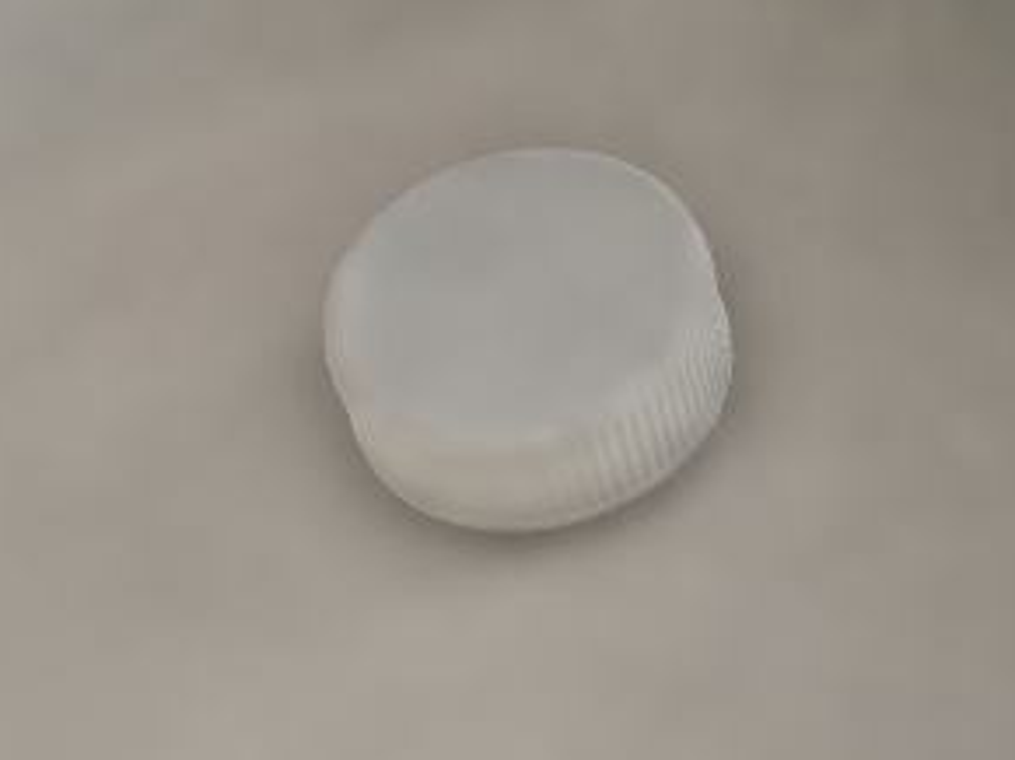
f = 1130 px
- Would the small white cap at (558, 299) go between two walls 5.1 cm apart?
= yes
